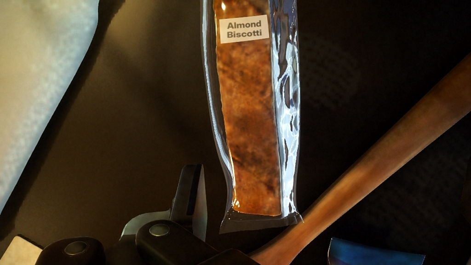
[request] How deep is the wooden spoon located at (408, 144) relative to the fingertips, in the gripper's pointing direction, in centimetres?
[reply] Approximately 6.2 centimetres.
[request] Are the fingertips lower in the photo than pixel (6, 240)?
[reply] No.
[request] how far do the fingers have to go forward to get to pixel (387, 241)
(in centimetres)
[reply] Approximately 6.9 centimetres.
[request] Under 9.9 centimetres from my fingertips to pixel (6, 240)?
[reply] no
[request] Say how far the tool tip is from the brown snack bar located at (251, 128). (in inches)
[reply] The fingertips are 2.2 inches from the brown snack bar located at (251, 128).
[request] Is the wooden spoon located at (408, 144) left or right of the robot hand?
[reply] Right for the wooden spoon located at (408, 144).
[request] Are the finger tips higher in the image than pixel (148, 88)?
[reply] No.
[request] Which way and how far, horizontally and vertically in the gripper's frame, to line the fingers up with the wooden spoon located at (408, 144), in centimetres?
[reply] The sideways and vertical offset from the gripper's axis to the wooden spoon located at (408, 144) is 5.2 centimetres right and 1.7 centimetres down.
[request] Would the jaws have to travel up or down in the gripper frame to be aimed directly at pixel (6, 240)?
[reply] In the tool frame, pointing straight at pixel (6, 240) requires the gripper to move down.
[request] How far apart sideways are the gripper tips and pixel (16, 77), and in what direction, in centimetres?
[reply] For pixel (16, 77): 12.6 centimetres left.
